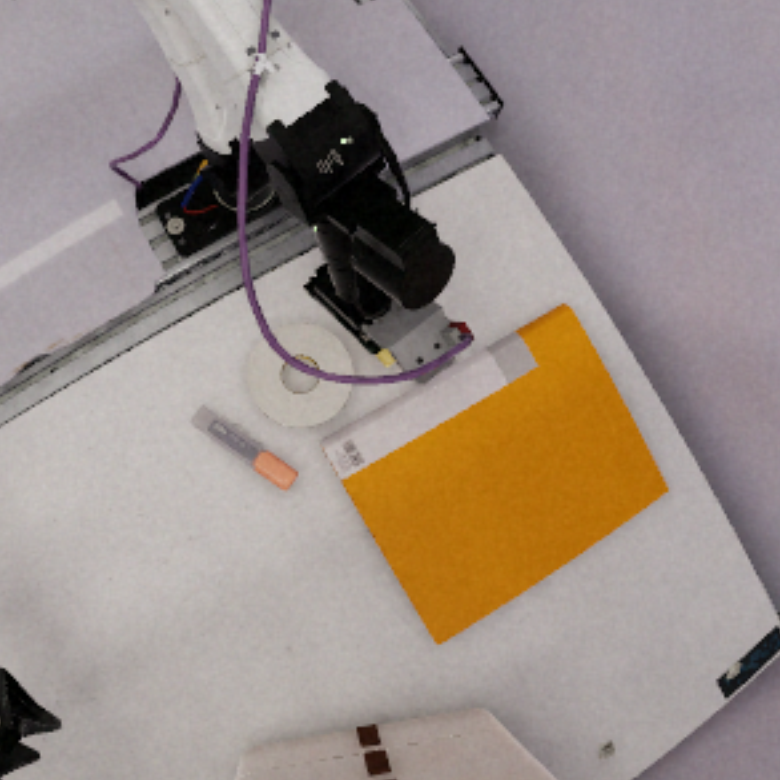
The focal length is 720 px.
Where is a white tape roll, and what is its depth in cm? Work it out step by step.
Location: (320, 403)
Edge pixels: (248, 368), (334, 415)
Size in the image = sqrt((334 - 248)^2 + (415 - 368)^2) = 98 px
True size: about 10.1 cm
Distance = focal length * true size / size in the image = 720 * 10.1 / 98 = 74.2 cm
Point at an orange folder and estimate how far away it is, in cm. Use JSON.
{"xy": [488, 528], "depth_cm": 72.3}
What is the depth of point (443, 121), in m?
0.820
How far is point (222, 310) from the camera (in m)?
0.750
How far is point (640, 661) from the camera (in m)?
0.718
